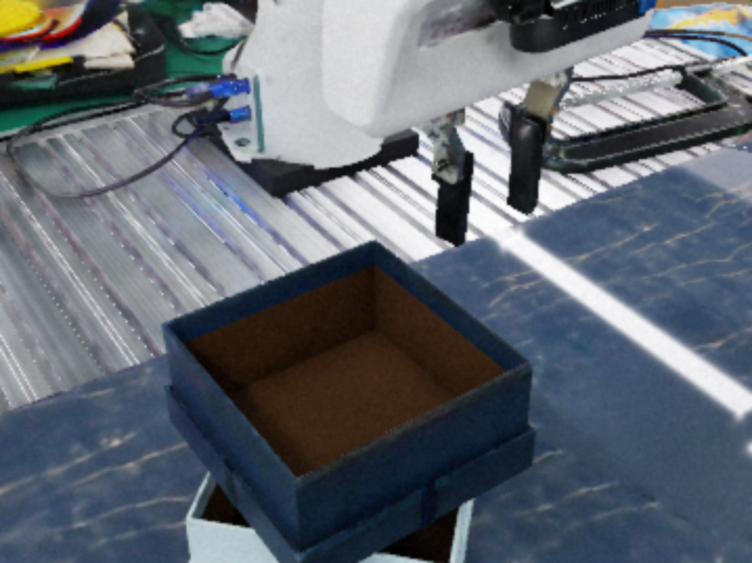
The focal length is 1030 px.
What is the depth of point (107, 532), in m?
0.645
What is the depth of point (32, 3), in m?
1.485
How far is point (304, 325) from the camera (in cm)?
63.0
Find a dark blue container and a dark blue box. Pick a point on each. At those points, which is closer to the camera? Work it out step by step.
Dark blue container: pixel (392, 522), depth ≈ 52.2 cm
Dark blue box: pixel (313, 404), depth ≈ 61.2 cm
Depths: 52.2 < 61.2
Closer to the camera: dark blue container
